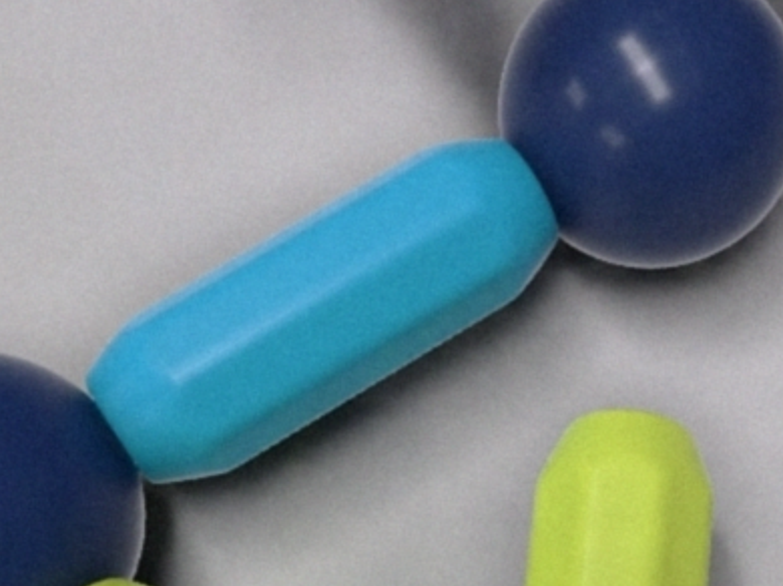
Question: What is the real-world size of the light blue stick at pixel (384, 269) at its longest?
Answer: 51 millimetres

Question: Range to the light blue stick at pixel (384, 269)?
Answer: 159 millimetres

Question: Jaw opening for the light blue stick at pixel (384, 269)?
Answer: 19 millimetres

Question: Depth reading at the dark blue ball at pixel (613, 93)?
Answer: 158 millimetres

